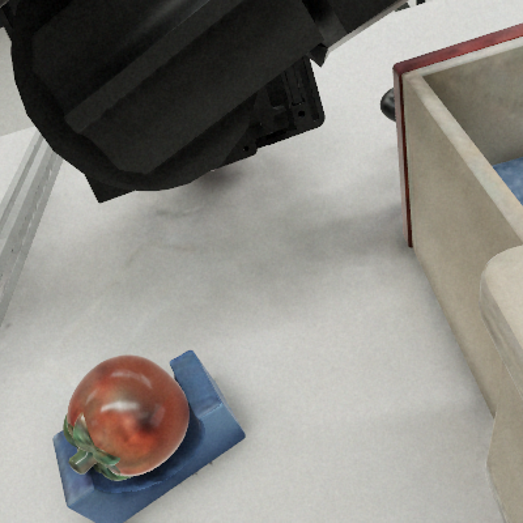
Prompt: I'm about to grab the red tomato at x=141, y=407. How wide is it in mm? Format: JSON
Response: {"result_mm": 39}

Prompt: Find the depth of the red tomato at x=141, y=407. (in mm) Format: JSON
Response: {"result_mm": 151}

